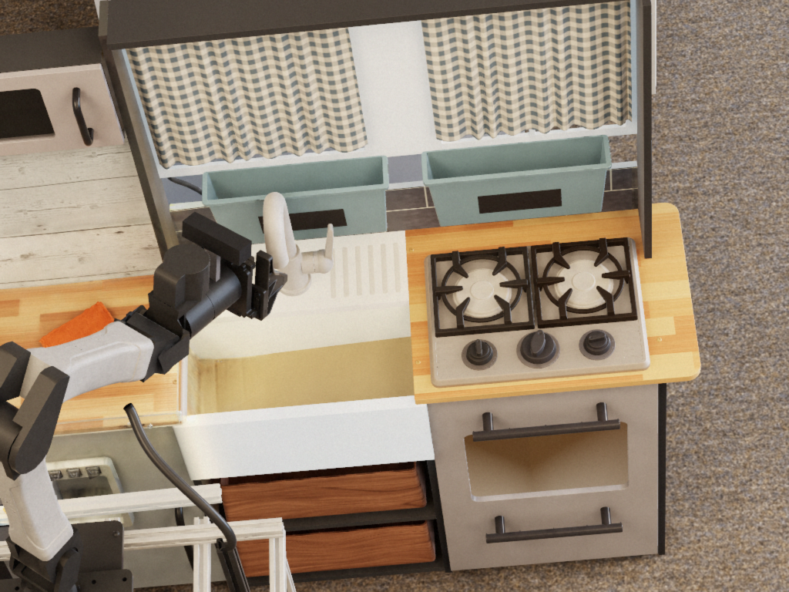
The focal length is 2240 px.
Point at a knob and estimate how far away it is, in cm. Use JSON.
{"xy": [535, 351], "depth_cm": 301.5}
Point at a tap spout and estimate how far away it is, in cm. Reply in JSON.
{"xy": [279, 243], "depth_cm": 294.6}
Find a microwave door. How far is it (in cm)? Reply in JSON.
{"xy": [60, 95], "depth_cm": 280.0}
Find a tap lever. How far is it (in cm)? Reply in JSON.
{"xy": [325, 260], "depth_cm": 310.6}
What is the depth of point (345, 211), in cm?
307.6
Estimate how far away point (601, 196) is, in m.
3.078
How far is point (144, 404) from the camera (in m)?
3.067
